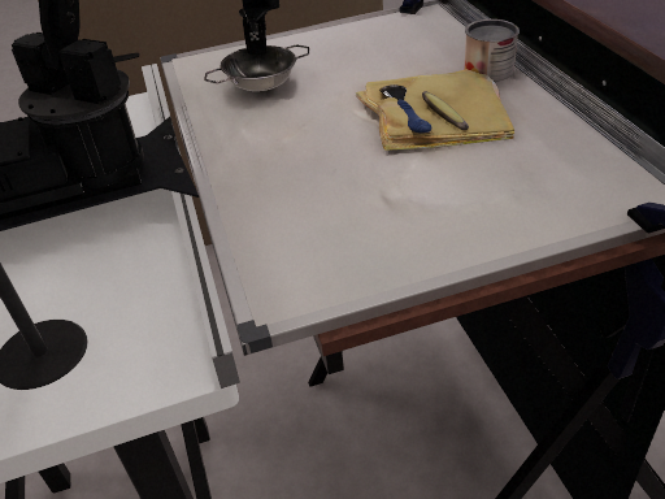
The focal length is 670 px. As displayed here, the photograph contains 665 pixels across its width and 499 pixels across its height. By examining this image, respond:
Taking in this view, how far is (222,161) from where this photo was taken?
0.765 metres

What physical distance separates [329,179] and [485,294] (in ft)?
0.726

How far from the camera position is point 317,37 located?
39.56 inches

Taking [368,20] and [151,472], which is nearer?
[151,472]

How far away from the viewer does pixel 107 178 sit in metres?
0.657

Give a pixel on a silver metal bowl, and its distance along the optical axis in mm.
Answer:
(242, 66), 908 mm

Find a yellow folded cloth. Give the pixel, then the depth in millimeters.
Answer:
(489, 113), 777 millimeters

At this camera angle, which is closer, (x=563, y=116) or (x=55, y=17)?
(x=55, y=17)

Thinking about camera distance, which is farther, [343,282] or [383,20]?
[383,20]

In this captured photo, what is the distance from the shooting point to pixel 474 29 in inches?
34.05

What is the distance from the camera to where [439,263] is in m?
0.608

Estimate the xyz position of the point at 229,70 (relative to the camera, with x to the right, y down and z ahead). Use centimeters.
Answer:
(-13.7, -23.7, 89.0)

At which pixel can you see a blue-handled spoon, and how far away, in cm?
[413, 124], 74.5 cm

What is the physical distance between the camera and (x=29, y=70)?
0.629 m

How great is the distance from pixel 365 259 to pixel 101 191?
272 mm

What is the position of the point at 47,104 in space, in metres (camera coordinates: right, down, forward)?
(-0.264, -0.134, 0.621)

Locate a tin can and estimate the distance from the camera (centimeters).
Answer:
[487,46], 82.6 centimeters

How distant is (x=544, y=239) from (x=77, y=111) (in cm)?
44.3

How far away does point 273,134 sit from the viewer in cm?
80.2

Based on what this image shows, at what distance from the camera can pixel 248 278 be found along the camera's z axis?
61.3 cm

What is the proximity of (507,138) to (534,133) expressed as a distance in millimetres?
34
